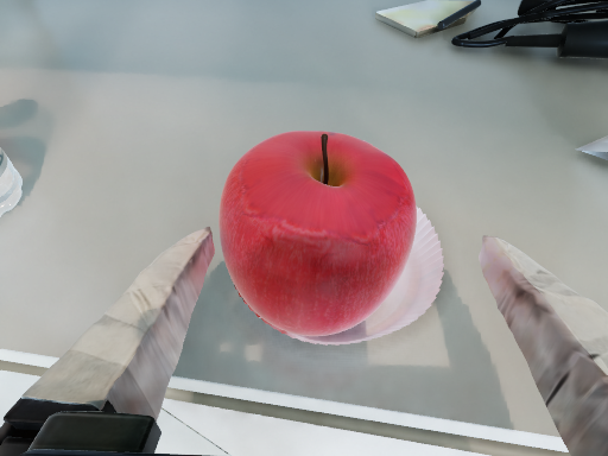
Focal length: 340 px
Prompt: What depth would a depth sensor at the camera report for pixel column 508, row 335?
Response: 0.153 meters.

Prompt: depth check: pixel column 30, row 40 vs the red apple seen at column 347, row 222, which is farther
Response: Pixel column 30, row 40.

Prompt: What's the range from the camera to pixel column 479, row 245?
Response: Pixel column 479, row 245 sits about 0.186 meters away.

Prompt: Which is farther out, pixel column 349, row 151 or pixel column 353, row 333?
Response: pixel column 353, row 333

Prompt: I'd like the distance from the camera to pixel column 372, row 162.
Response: Looks like 0.122 meters.

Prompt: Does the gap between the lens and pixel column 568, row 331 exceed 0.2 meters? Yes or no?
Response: No

